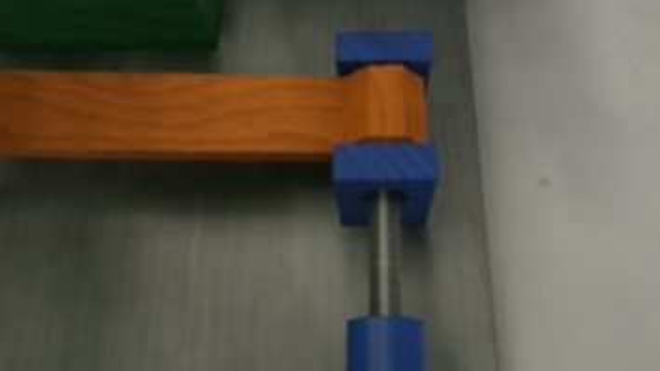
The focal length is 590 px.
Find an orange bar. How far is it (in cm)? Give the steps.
Location: (113, 122)
Endpoints: (159, 73), (160, 159)
Size in pixels = sqrt((160 - 159)**2 + (159 - 73)**2) = 86 px
Actual size ~ 1.9 cm
Distance from the camera = focal length * actual size / size in pixels = 590 * 1.9 / 86 = 13.0 cm
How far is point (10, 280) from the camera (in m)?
0.13
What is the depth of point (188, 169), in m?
0.14
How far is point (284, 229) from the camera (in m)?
0.14
